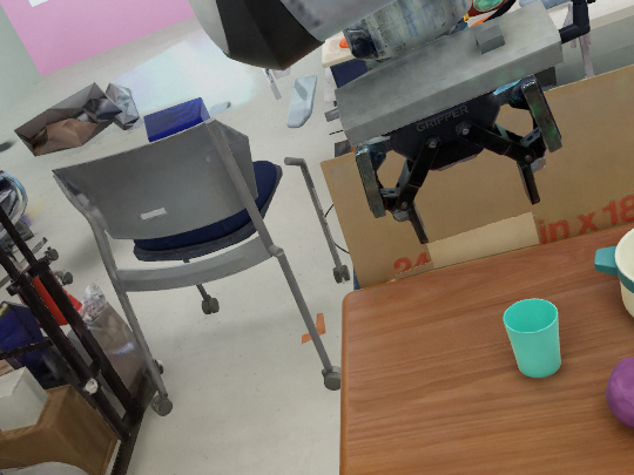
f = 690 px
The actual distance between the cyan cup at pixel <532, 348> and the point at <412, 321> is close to 17.6 centimeters.
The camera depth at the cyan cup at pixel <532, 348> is 64.0 centimeters.
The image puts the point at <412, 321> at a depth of 79.2 centimeters.
